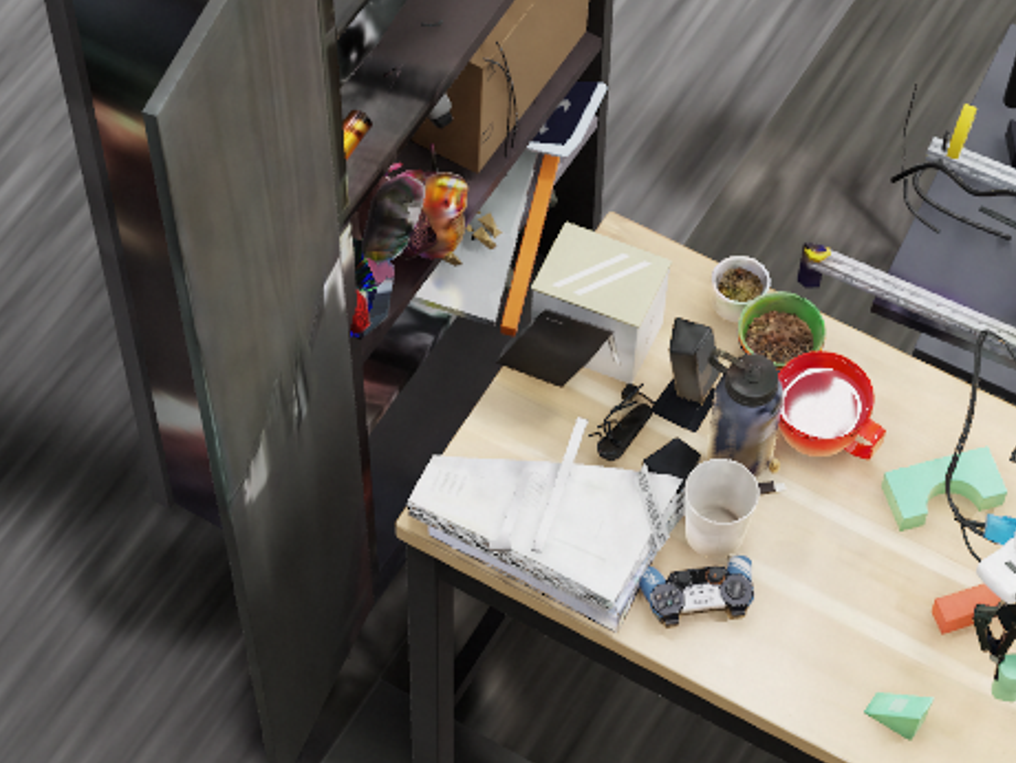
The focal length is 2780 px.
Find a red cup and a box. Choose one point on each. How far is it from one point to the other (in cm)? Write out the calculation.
Red cup: at (836, 417), depth ≈ 379.6 cm
Box: at (587, 265), depth ≈ 378.1 cm
Difference across the image ≈ 39.9 cm
Depth difference = 379.6 - 378.1 = 1.5 cm
Straight-line distance = √(difference across the image² + depth difference²) = √(39.9² + 1.5²) = 39.9 cm
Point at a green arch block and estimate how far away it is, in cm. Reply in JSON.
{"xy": [913, 486], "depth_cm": 375.8}
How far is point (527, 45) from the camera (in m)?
4.270
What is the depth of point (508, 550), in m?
3.635
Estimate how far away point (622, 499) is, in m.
3.719
